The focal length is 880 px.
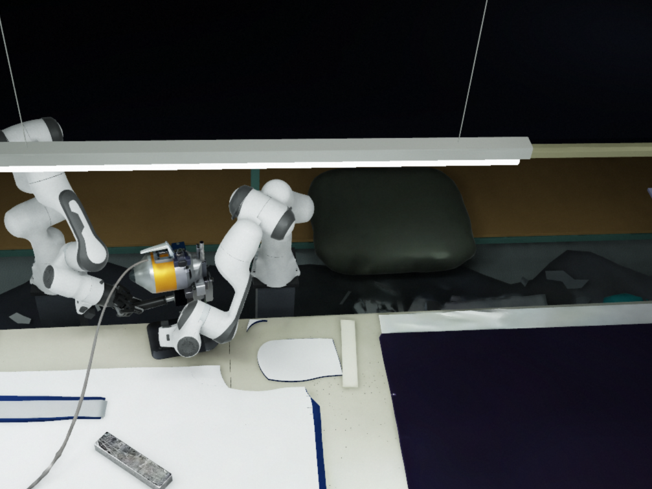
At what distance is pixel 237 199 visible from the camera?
272.6 cm

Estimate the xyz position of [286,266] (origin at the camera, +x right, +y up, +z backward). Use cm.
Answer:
(-14.6, -8.1, -323.8)

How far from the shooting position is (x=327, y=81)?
4302 millimetres

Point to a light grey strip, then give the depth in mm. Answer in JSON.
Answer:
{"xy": [54, 408], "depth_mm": 2795}

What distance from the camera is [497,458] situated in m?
2.775

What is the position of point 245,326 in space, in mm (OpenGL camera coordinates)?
(-287, -292, -3131)

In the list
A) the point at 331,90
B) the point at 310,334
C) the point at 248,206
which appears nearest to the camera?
the point at 248,206

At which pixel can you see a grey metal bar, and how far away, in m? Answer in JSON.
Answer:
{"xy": [158, 482], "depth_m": 2.594}

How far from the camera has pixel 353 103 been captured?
417.9 cm

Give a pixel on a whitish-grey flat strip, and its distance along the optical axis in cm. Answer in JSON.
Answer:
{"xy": [570, 319], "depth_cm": 325.1}

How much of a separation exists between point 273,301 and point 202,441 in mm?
723

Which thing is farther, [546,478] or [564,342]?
[564,342]

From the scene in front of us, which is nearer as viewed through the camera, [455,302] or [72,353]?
[72,353]

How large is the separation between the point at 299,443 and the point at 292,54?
7.666 ft

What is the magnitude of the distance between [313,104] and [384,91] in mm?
372

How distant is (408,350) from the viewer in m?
3.089

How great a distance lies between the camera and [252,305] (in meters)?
4.318

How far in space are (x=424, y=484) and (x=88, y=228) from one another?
1295mm

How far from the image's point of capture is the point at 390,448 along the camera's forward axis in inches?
109.57

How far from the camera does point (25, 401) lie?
280.6 cm
